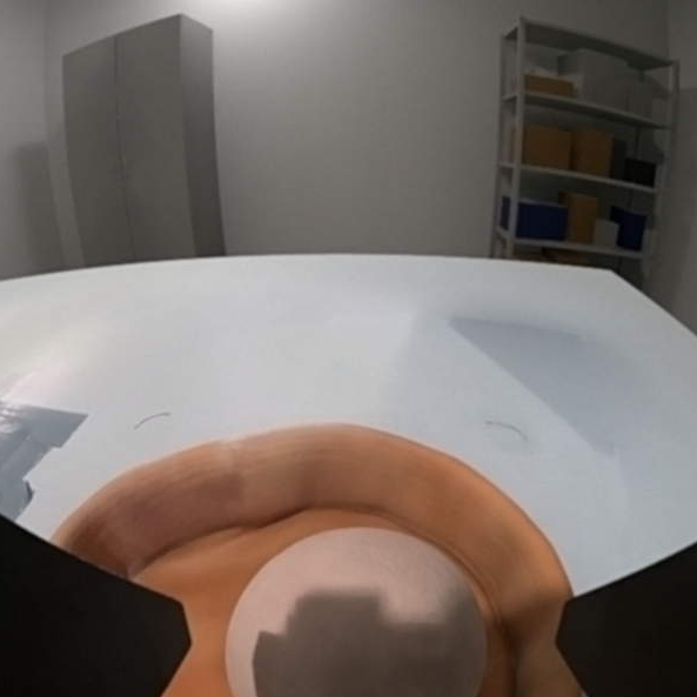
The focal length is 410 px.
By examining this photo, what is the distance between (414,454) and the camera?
19.7 cm

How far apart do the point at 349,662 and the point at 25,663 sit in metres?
0.073

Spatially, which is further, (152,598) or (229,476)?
(229,476)

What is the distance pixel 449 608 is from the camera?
91 mm

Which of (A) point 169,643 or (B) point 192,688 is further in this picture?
(B) point 192,688

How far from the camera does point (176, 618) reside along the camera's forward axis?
6.1cm

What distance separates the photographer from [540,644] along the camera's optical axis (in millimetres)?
111

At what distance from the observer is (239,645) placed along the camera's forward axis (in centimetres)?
8.9

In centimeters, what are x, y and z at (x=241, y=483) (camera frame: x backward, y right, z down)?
(-20.8, -5.8, 7.2)

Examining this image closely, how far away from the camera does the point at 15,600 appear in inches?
1.09

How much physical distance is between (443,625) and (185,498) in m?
0.157

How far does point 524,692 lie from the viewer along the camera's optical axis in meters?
0.108

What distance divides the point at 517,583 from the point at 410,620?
0.087 metres

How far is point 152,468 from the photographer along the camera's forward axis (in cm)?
18.6

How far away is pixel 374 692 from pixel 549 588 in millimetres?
90

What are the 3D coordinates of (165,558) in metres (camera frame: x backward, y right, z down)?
(-0.185, -0.100, 0.111)

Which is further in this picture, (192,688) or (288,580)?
(192,688)
